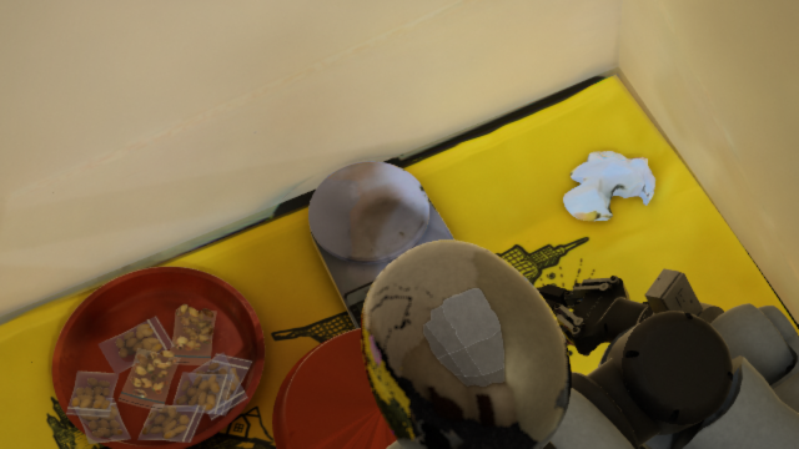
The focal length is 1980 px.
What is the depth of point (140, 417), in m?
2.31
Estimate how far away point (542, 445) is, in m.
1.45
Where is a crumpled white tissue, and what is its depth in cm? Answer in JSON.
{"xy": [634, 175], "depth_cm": 243.2}
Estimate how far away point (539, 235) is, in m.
2.43
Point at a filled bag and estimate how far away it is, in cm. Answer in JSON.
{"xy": [215, 388], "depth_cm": 228.7}
